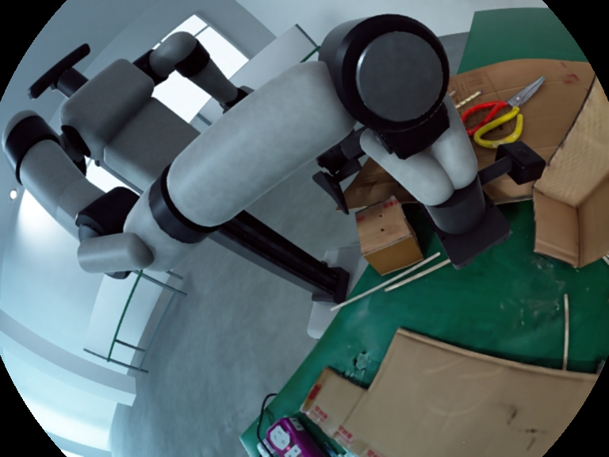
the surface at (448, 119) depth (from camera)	0.12 m
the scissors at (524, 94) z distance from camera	0.20 m
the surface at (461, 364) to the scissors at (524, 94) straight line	0.43 m
